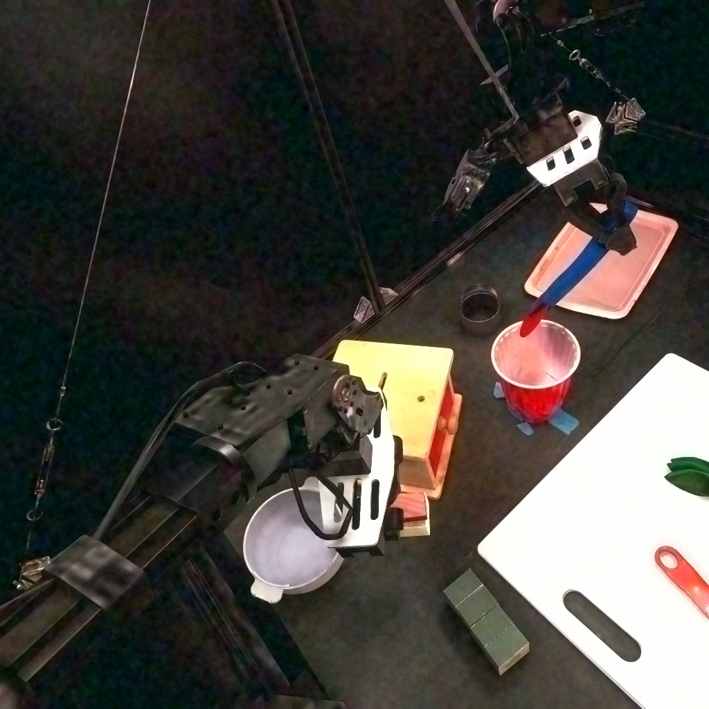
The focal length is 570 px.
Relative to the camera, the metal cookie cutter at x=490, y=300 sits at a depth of 0.843 m.
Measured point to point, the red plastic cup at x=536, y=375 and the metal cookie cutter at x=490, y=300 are 0.146 m apart.
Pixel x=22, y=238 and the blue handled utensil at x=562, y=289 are 0.524 m apart.
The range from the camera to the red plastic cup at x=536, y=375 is 0.751 m.
